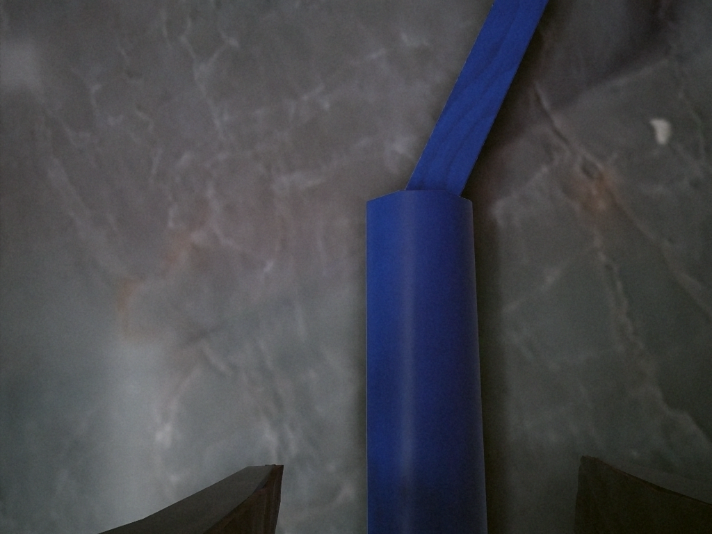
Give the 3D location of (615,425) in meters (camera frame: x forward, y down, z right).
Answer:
(0.117, 0.030, 0.049)

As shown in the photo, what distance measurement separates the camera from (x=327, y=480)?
11.8 centimetres

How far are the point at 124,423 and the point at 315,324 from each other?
0.044 metres

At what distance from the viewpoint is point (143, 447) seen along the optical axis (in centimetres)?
12.3

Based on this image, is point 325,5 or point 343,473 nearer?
point 343,473

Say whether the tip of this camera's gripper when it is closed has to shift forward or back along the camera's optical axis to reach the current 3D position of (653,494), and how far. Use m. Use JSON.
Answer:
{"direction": "back", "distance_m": 0.023}

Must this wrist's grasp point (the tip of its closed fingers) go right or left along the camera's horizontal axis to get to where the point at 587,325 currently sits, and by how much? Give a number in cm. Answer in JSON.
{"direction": "right", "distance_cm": 3.5}

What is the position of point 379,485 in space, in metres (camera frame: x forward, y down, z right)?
(0.102, 0.037, 0.004)

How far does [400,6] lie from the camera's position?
141 mm

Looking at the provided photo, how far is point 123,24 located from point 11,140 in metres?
0.038

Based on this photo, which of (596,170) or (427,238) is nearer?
(427,238)

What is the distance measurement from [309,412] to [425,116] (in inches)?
2.68

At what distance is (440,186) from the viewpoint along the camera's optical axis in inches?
4.54

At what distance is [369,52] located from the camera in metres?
0.139

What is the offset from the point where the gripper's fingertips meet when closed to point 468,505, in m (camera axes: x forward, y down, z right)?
(0.011, 0.004, 0.008)

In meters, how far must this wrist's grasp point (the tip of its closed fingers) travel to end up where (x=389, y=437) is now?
0.016

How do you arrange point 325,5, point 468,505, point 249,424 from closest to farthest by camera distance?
point 468,505
point 249,424
point 325,5

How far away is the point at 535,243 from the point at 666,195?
1.13 inches

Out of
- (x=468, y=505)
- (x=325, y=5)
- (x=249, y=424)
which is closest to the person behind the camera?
(x=468, y=505)

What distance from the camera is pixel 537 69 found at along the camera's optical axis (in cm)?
13.5

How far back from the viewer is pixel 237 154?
0.136 meters

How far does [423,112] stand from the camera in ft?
0.441

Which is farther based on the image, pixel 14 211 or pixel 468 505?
pixel 14 211

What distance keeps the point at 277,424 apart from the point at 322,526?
21mm

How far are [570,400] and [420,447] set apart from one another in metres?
0.036

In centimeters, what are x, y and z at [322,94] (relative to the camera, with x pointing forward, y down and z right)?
(13.7, -3.9, -0.7)

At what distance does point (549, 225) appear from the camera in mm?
126
